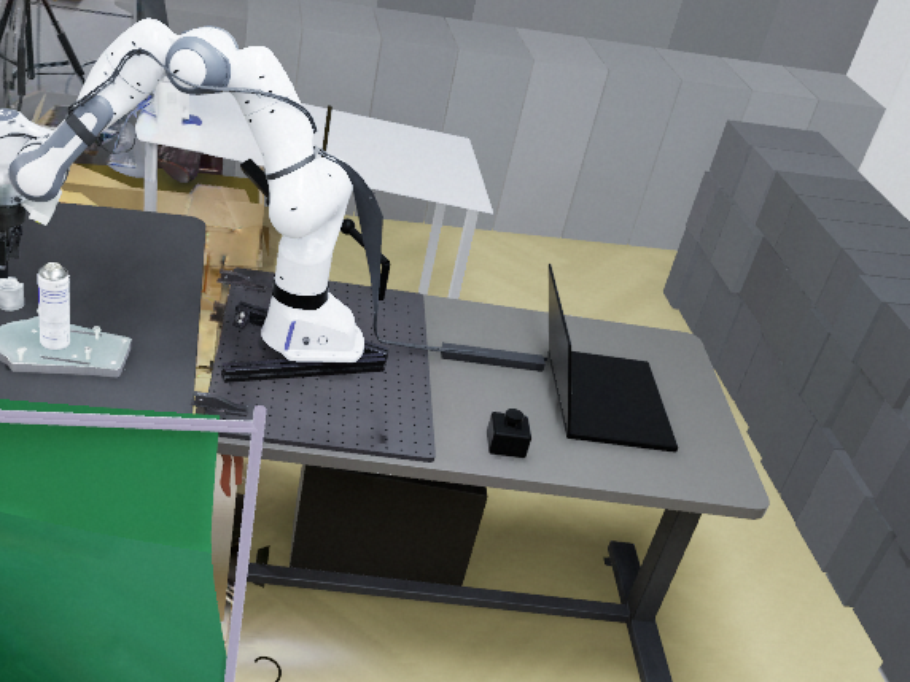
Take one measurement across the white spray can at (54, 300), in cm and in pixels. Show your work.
True span ≈ 18.6 cm
Opposite edges: (54, 262), (54, 349)
Span in the image = 349 - 262 = 87 px
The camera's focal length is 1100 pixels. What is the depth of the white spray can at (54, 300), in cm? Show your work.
Depth = focal length * true span / span in the image = 1100 * 18.6 / 87 = 235.2 cm
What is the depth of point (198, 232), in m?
2.83
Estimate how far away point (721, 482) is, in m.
2.35
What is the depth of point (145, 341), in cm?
240.6
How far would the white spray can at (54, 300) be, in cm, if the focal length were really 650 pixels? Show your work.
Depth = focal length * true span / span in the image = 650 * 18.6 / 87 = 139.0 cm
